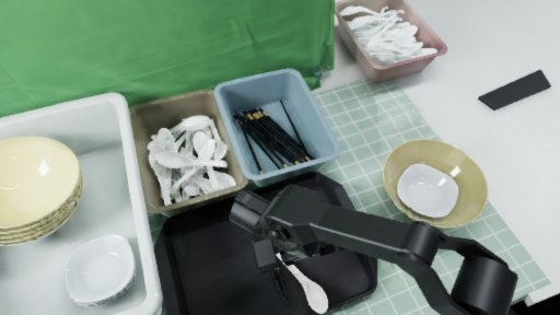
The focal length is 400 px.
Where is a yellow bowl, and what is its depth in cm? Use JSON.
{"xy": [450, 165], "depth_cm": 91.1}
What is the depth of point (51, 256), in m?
0.829
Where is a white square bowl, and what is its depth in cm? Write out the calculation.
Location: (435, 191)
Endpoints: (400, 178), (454, 205)
Apparent span = √((454 − 400)² + (205 − 178)²) = 60 px
Actual span ≈ 12.7 cm
Distance from the camera = focal length × actual span / apparent span = 400 × 12.7 / 60 = 84.7 cm
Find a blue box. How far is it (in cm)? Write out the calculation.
Location: (243, 96)
Endpoints: (231, 141), (320, 108)
Apparent span = √((320 − 231)² + (141 − 108)²) = 95 px
Actual span ≈ 23.0 cm
Distance from the camera = focal length × actual span / apparent span = 400 × 23.0 / 95 = 96.8 cm
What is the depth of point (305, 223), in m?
0.511
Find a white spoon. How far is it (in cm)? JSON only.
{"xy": [318, 304], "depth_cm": 76.6}
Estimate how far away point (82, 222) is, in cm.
87.2
